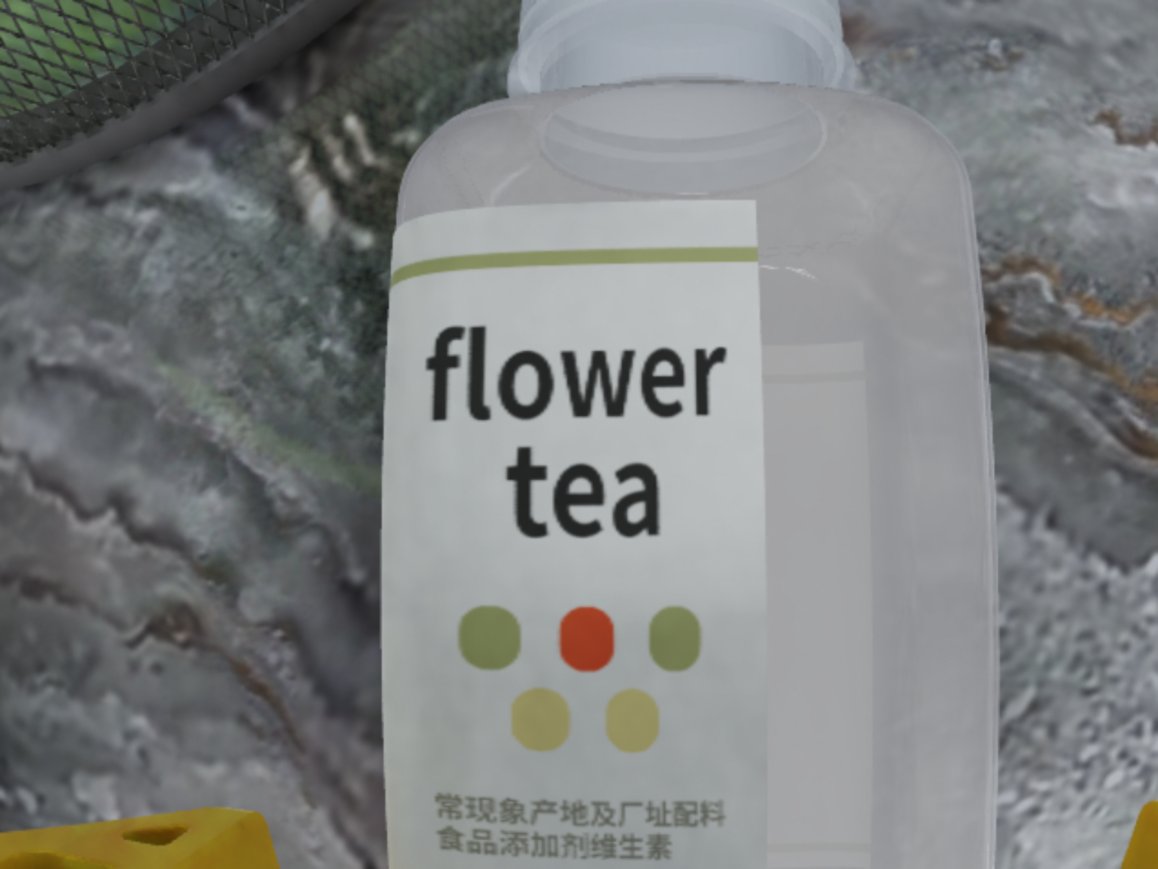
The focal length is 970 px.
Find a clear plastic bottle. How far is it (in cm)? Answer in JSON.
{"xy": [666, 595], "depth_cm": 7.6}
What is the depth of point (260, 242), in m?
0.143
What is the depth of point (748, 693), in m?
0.075
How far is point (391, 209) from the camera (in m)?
0.143
